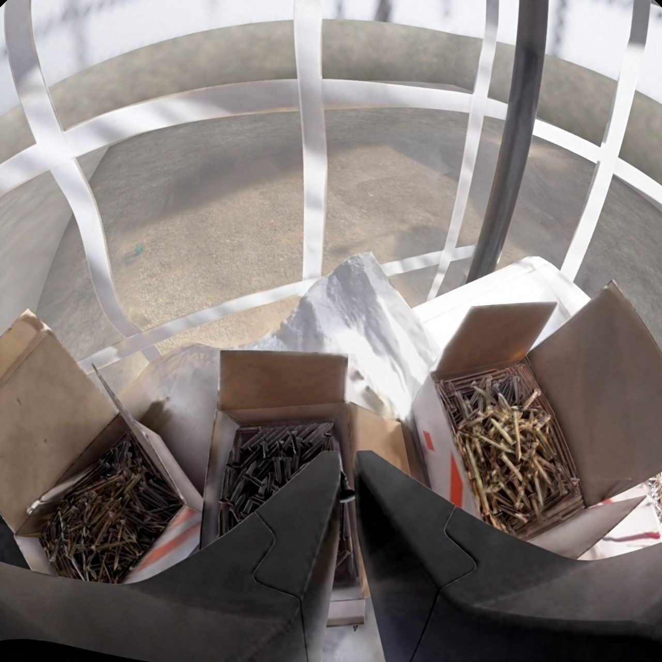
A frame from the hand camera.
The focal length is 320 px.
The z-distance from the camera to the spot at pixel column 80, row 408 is 157 mm.
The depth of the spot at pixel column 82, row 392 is 161 mm.
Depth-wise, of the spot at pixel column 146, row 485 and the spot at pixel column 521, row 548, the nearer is the spot at pixel column 521, row 548.
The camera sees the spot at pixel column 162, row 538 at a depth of 125 mm.
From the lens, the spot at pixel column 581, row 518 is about 118 mm away.
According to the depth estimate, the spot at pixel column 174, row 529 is 131 mm from the camera.
